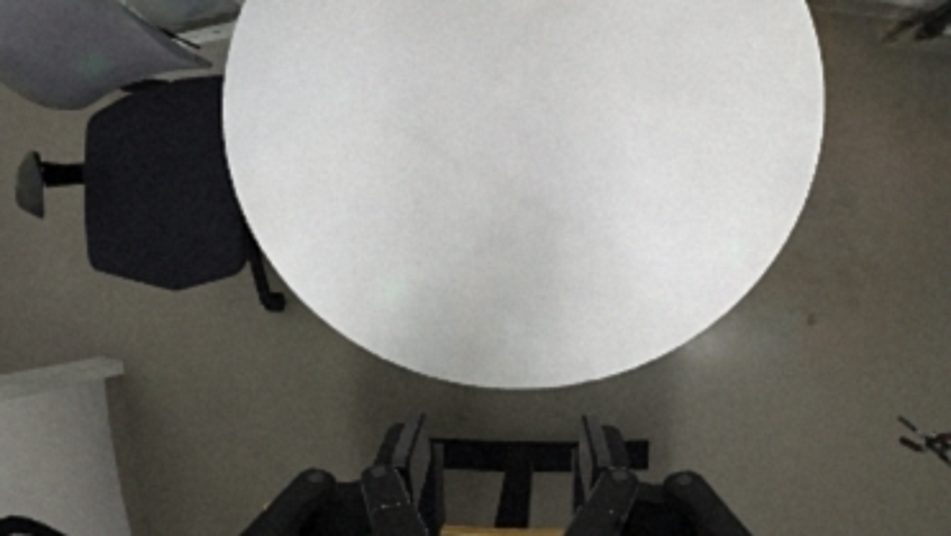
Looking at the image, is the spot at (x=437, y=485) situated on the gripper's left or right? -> left
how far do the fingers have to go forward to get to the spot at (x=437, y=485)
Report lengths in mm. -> about 330 mm
